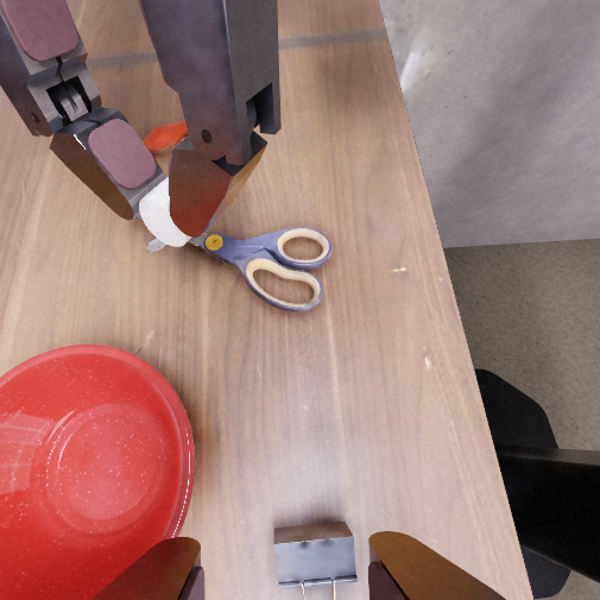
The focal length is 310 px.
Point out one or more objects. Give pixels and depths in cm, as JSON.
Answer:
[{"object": "red bowl", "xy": [8, 532], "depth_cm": 16.1}, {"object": "scissors", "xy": [241, 259], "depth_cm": 27.3}, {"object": "clip", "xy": [304, 545], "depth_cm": 17.9}]

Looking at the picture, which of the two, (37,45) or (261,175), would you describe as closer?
(37,45)

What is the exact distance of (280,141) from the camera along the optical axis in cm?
35.0

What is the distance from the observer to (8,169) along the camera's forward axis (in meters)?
0.314

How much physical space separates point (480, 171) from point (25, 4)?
1090mm

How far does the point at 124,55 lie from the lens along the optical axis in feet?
1.299

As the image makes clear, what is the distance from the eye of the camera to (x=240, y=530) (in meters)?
0.197

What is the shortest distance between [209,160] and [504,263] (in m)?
1.476

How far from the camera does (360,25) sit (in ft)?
1.428

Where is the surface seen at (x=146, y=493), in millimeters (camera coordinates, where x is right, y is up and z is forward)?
(-116, -146, 199)

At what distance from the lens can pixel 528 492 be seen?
487 millimetres

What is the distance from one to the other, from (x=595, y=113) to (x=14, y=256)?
1.194m

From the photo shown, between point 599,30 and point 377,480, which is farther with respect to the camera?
point 599,30

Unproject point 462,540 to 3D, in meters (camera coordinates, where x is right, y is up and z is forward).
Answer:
(0.108, -0.168, 0.210)

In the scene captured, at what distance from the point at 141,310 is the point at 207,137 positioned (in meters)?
0.189

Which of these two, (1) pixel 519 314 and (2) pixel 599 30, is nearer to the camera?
(2) pixel 599 30

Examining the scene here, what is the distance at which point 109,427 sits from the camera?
0.707 ft

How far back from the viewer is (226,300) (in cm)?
27.0
